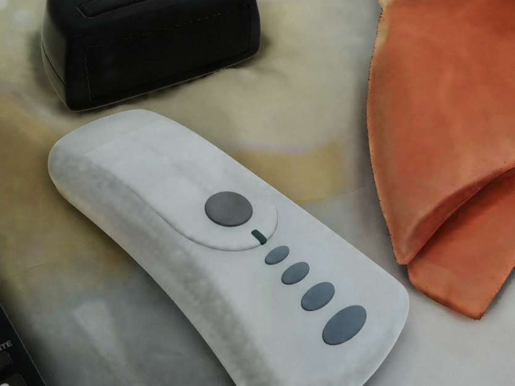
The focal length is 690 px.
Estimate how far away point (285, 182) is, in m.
0.284
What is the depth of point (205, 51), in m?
0.326
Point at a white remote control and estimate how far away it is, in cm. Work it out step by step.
Position in the image: (209, 207)
Edges: (178, 306), (270, 185)
Span in the image = sqrt((270 - 178)^2 + (306 - 185)^2) = 152 px
Real span: about 4.9 cm
Distance = focal length * real span / span in the image = 690 * 4.9 / 152 = 22.2 cm
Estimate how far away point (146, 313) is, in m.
0.238
